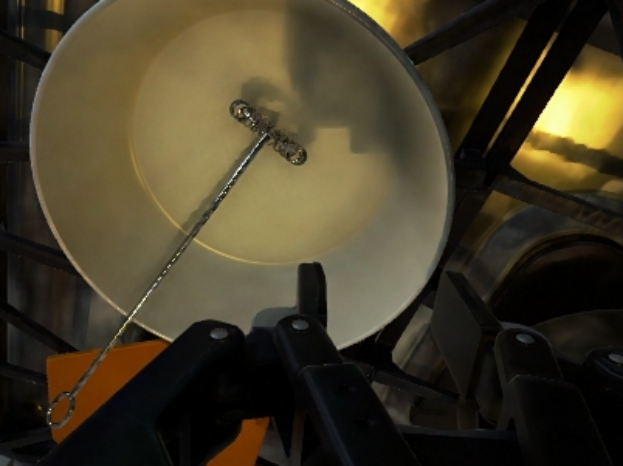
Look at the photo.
Question: how far the coil whisk at pixel (107, 347) from the surface at (499, 256)
Answer: 10 inches

Question: Camera-to-coil whisk at pixel (107, 347) range?
Answer: 10 inches

Question: Depth to the surface at (265, 39), please.
Answer: 10 inches

Question: Okay, how far behind the surface at (536, 99) does the surface at (499, 256) sit?
Answer: 4 inches

Question: At what distance from the camera does the surface at (205, 102) appear?
Answer: 10 inches

Question: How far off is the surface at (86, 375) from whoever took this picture?
Answer: 10 inches

Question: What's the distance between the surface at (265, 39) and the surface at (536, 99)?
Answer: 6 inches

Question: What's the depth to the surface at (340, 118)?
Answer: 10 inches

